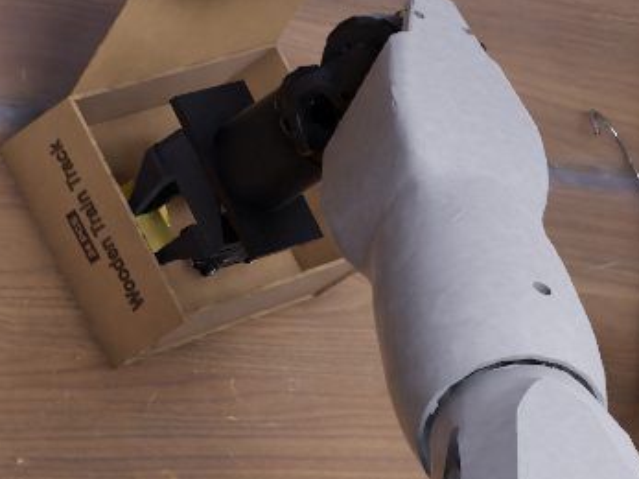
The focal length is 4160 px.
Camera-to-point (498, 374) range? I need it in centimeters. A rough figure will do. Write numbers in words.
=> Two hundred centimetres.
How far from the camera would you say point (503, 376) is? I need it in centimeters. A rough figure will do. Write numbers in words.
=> One hundred ninety-nine centimetres.
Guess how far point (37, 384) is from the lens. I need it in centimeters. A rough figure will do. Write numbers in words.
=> Two hundred thirty-five centimetres.
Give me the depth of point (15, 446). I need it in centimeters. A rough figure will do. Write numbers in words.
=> Two hundred thirty-two centimetres.
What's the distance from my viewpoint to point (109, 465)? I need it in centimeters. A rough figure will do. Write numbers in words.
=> Two hundred thirty-seven centimetres.
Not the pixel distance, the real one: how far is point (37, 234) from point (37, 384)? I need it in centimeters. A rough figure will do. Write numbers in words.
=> Ten centimetres.
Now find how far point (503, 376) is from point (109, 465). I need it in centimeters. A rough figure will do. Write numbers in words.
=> Forty-three centimetres.
